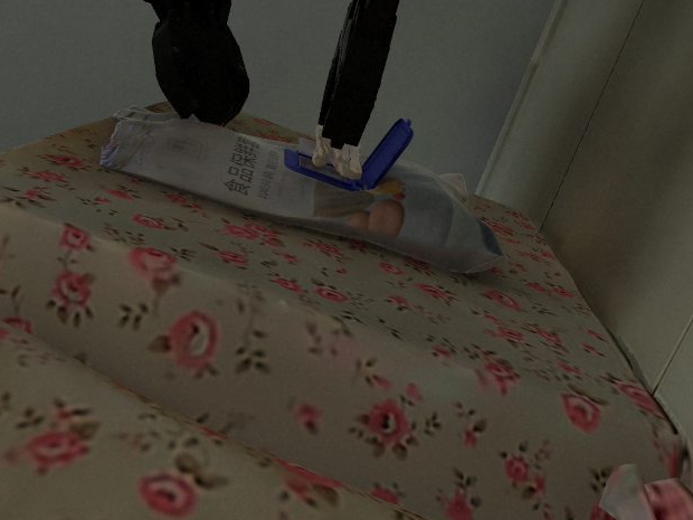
Depth of the spot at pixel column 524, row 186 from the viewer? In mm, please. Number only. -> 1004
The spot at pixel column 418, row 172 — depth? In mm, please. Number only. -> 619
Quick one: depth of the spot at pixel column 624, row 3? In mm, please. Number only. -> 835
What's the distance to the spot at pixel column 529, row 104 from the camera position? In mm, please. Number only. -> 1166
How far off is the spot at pixel column 657, row 390 from whoever took this picture? In mm, please. Number only. -> 455
camera to the spot at pixel column 229, row 170 distance pls
In mm, please. Number only. -> 537
What's the distance to the spot at pixel column 339, row 113 from the camera position? In mm, please. Number only. -> 473
